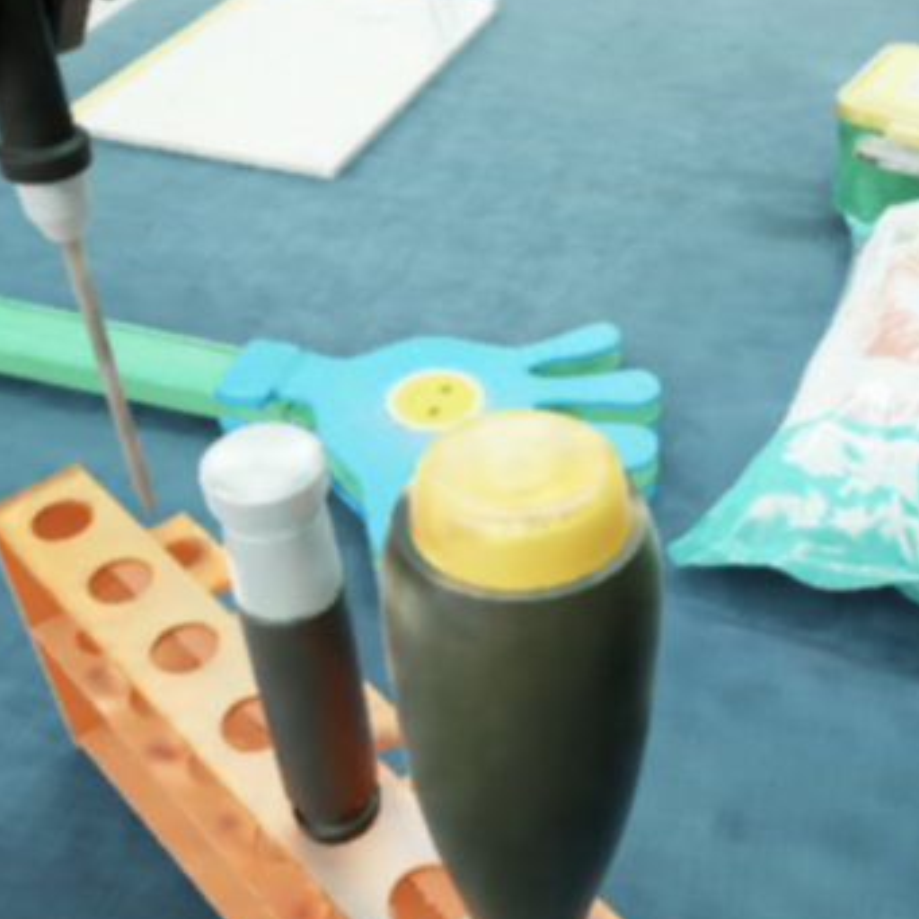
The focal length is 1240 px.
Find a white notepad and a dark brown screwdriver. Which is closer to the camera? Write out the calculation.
White notepad: pixel (222, 76), depth ~ 62.9 cm
Dark brown screwdriver: pixel (548, 537), depth ~ 12.2 cm
Comparison: 12.2 < 62.9
Closer to the camera: dark brown screwdriver
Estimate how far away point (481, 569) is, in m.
0.123
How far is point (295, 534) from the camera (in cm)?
16.7
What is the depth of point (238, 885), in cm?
29.5
